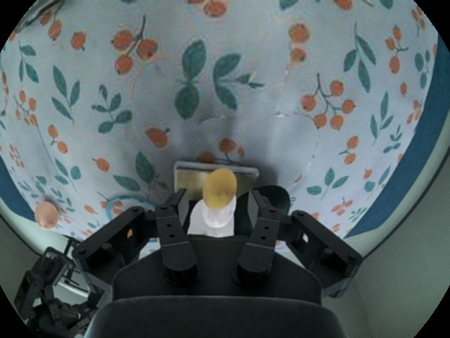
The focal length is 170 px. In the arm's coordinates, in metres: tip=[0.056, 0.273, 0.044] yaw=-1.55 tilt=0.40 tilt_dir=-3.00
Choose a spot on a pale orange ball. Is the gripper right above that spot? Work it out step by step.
Pale orange ball: at (49, 213)
Where the gripper would land: (218, 191)
Error right in the picture: about -0.355 m
Error up in the picture: about -0.114 m
Picture right, in the arm's axes = (cos(yaw), sin(yaw)) = (cos(-1.55), sin(-1.55)) = (0.021, -1.000)
Picture up, in the arm's axes = (-sin(yaw), cos(yaw)) = (1.000, 0.021)
Move = error right * picture right + error up * picture up = -0.355 * (0.021, -1.000) + (-0.114) * (1.000, 0.021) = (-0.121, 0.353) m
Goal = tip + move = (0.056, 0.273) + (-0.121, 0.353) = (-0.065, 0.626) m
Length of the move = sqrt((-0.121)^2 + 0.353^2) = 0.373 m
Lined up (within 0.02 m)? 0.373 >= 0.02, so no
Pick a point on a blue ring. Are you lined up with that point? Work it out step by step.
Blue ring: at (138, 198)
Where the gripper would land: (218, 191)
Error right in the picture: about -0.118 m
Error up in the picture: about -0.073 m
Picture right, in the arm's axes = (cos(yaw), sin(yaw)) = (cos(-1.55), sin(-1.55)) = (0.021, -1.000)
Picture up, in the arm's axes = (-sin(yaw), cos(yaw)) = (1.000, 0.021)
Move = error right * picture right + error up * picture up = -0.118 * (0.021, -1.000) + (-0.073) * (1.000, 0.021) = (-0.075, 0.116) m
Goal = tip + move = (0.056, 0.273) + (-0.075, 0.116) = (-0.019, 0.389) m
Length of the move = sqrt((-0.075)^2 + 0.116^2) = 0.138 m
Lined up (within 0.02 m)? 0.138 >= 0.02, so no
